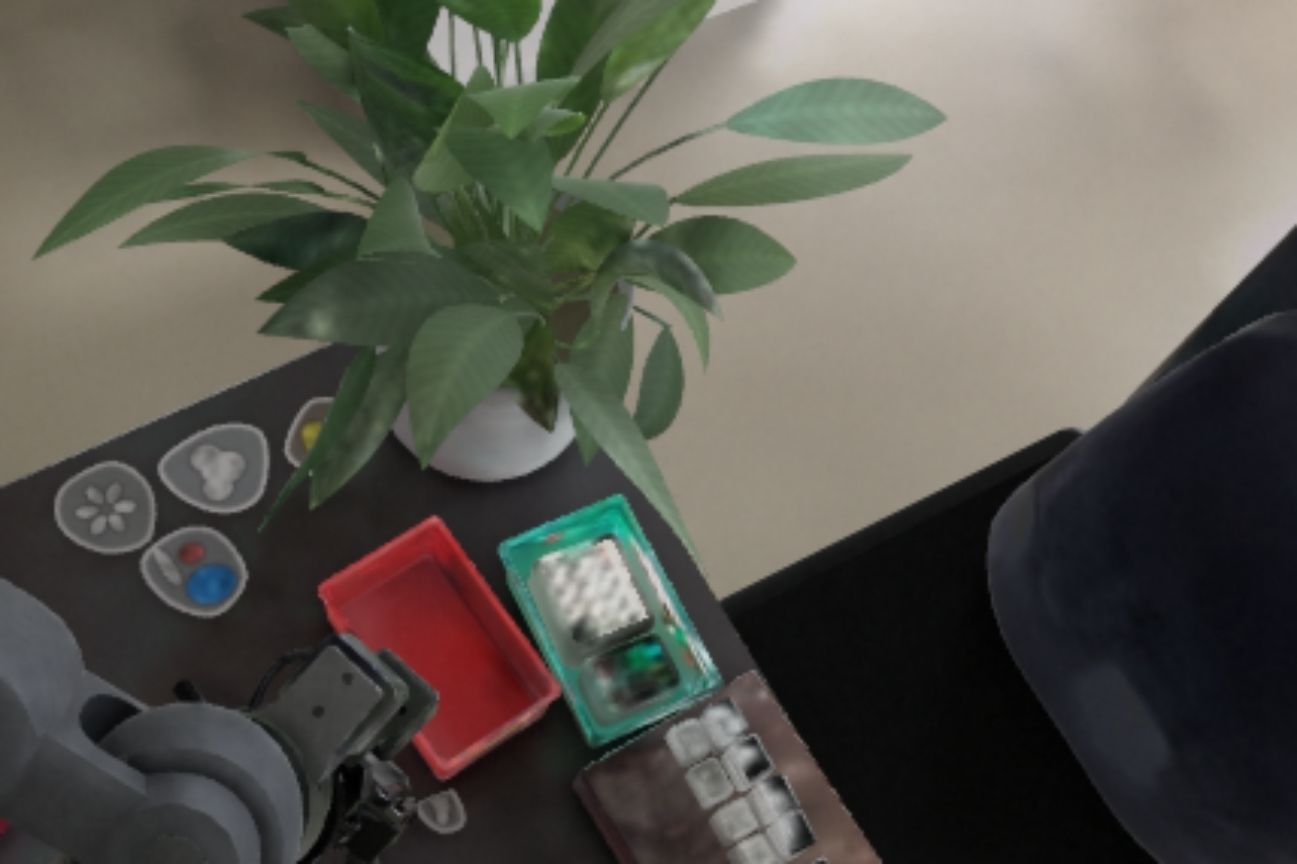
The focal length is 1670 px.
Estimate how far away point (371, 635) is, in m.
1.10
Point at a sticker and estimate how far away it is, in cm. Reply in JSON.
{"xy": [113, 522], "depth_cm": 111.6}
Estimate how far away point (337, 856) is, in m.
1.05
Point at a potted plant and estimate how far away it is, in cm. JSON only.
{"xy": [456, 341], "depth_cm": 82.3}
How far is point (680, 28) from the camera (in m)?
0.83
